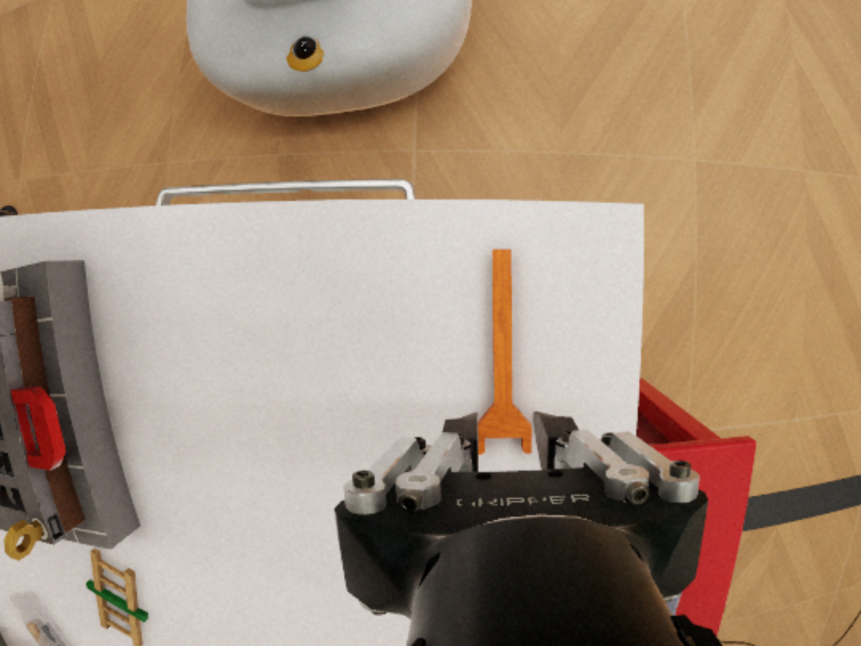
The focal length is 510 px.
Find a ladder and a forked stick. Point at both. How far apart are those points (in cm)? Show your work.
Ladder: pixel (131, 587), depth ≈ 26.2 cm
Forked stick: pixel (512, 425), depth ≈ 26.8 cm
Gap across the image ≈ 33.2 cm
Depth gap = 26.8 - 26.2 = 0.6 cm
Straight-line distance = sqrt(gap across the image^2 + depth gap^2) = sqrt(33.2^2 + 0.6^2) = 33.2 cm
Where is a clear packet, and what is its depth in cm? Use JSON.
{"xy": [40, 610], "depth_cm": 26.1}
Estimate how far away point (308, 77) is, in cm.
75.4
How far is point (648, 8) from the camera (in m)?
1.027
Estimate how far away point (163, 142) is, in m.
0.992
